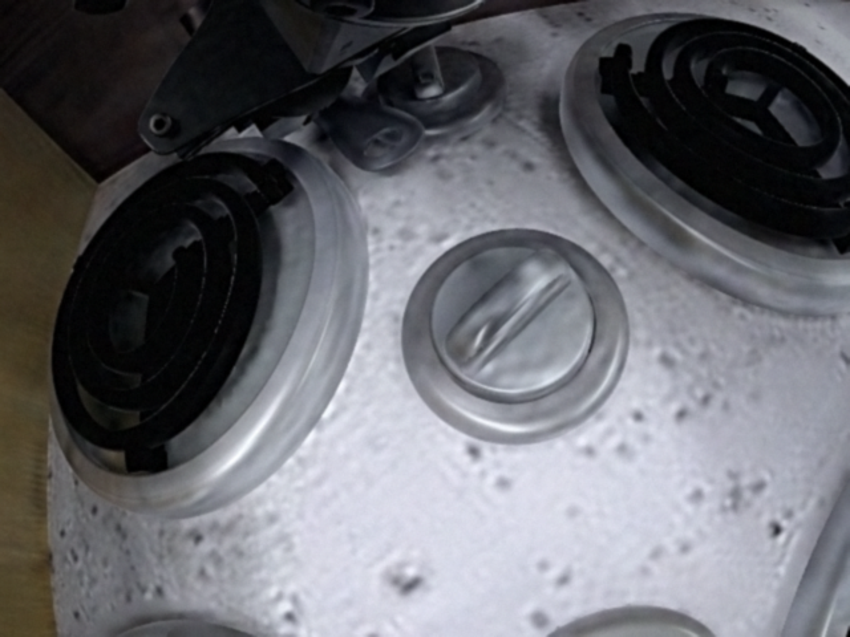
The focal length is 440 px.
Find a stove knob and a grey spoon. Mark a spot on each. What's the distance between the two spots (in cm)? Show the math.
Stove knob: pixel (510, 307), depth ≈ 8.3 cm
Grey spoon: pixel (352, 122), depth ≈ 13.8 cm
Gap across the image ≈ 7.6 cm
Depth gap = 13.8 − 8.3 = 5.5 cm
Distance = √(gap across the image² + depth gap²) = √(7.6² + 5.5²) = 9.4 cm
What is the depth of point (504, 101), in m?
0.136
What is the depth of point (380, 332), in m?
0.111
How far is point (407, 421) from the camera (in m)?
0.100
